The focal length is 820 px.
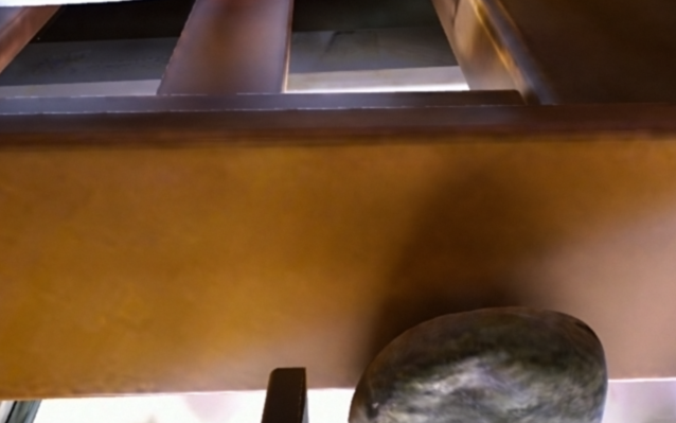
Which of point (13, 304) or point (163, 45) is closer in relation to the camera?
point (13, 304)

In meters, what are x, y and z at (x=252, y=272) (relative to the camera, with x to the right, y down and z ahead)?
(-0.017, 0.012, 0.166)

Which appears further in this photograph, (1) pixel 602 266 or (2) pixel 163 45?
(2) pixel 163 45

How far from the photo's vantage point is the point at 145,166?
153 millimetres

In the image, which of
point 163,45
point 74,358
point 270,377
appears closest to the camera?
point 270,377

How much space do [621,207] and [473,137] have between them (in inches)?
1.36

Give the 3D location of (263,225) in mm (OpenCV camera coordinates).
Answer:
(-15, 3, 160)

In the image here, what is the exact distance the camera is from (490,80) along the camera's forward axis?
0.26m

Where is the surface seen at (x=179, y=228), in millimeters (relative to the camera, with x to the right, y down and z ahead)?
(-31, 3, 160)

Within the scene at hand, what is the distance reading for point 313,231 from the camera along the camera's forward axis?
0.530 feet

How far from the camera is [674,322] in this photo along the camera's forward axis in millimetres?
176

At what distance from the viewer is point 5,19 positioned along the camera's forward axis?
297 millimetres

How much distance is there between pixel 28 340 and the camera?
17.4cm

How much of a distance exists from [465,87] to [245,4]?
0.12m

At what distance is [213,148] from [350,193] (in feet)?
0.09

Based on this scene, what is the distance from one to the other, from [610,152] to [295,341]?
0.08 m

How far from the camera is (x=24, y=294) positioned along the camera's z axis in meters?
0.17

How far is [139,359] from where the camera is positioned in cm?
17.7

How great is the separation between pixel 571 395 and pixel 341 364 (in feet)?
0.17

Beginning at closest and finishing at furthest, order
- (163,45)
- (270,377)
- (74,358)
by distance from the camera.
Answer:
(270,377)
(74,358)
(163,45)

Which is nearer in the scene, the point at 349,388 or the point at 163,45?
the point at 349,388

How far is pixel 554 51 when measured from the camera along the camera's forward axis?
0.22 m

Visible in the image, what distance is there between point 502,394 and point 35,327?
0.10 metres
